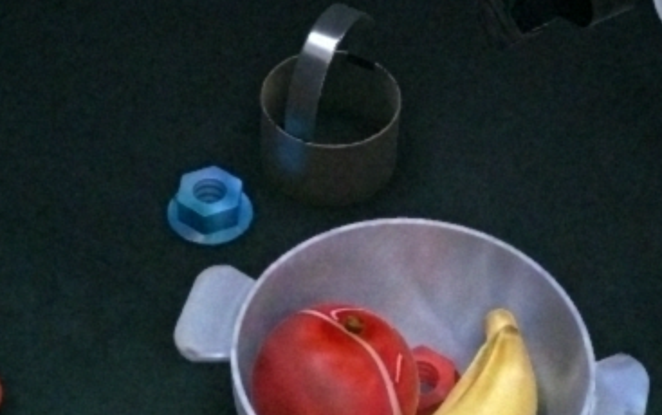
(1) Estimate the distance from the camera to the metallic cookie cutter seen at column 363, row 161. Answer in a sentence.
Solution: In camera coordinates, the metallic cookie cutter seen at column 363, row 161 has a depth of 685 millimeters.
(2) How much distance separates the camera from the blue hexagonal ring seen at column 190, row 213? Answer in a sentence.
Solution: The distance between the lens and the blue hexagonal ring seen at column 190, row 213 is 680 millimeters.
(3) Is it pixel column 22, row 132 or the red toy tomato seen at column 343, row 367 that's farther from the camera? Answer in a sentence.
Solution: Between pixel column 22, row 132 and the red toy tomato seen at column 343, row 367, the object deeper in the scene is pixel column 22, row 132.
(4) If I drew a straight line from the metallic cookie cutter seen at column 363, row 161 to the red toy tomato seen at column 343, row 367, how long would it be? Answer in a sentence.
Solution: distance from the metallic cookie cutter seen at column 363, row 161 to the red toy tomato seen at column 343, row 367 is roughly 134 millimeters
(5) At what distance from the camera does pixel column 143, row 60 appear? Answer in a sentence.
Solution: From the viewpoint of this photo, pixel column 143, row 60 is 753 millimeters away.
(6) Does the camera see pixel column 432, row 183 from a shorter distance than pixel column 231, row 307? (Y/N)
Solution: N
